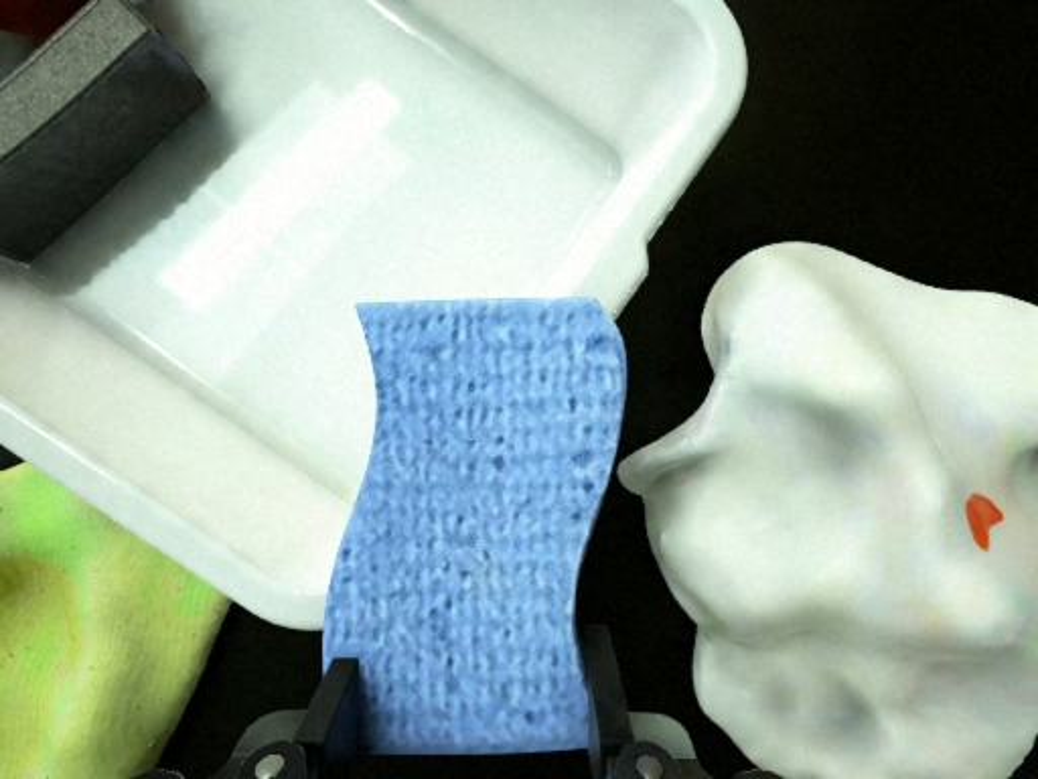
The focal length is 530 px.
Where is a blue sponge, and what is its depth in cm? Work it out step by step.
Pixel: (465, 504)
Edge pixels: (450, 754), (496, 298)
Span in pixels = √((496 - 450)² + (754 - 298)²) = 458 px
Actual span ≈ 11.0 cm
Depth = focal length × actual span / span in pixels = 530 × 11.0 / 458 = 12.7 cm
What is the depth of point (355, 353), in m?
0.271
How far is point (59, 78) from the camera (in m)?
0.219
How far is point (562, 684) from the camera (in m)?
0.126
